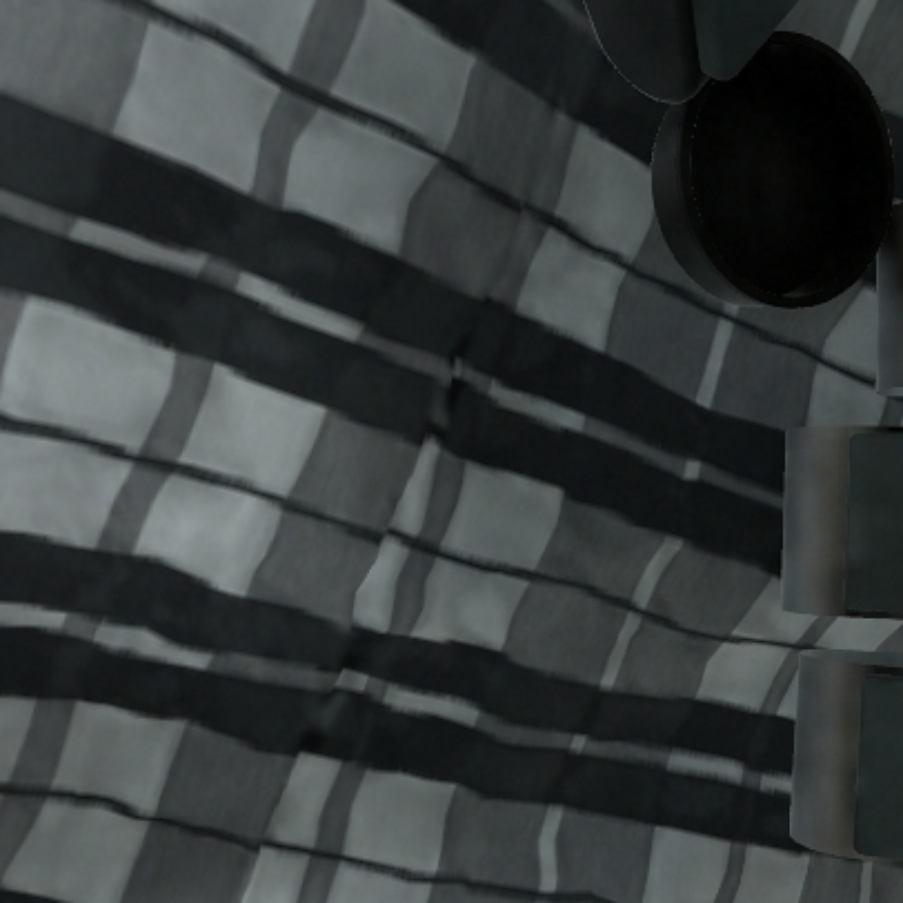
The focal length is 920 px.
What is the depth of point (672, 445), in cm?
16.9
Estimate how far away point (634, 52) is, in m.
0.10
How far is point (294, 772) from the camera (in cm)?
16.3
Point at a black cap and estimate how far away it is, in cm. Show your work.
Pixel: (804, 201)
Edge pixels: (673, 258), (880, 110)
Size in the image = sqrt((880 - 673)**2 + (258 - 110)**2) = 254 px
Physical size ~ 3.3 cm
Distance from the camera = focal length * physical size / size in the image = 920 * 3.3 / 254 = 12.0 cm
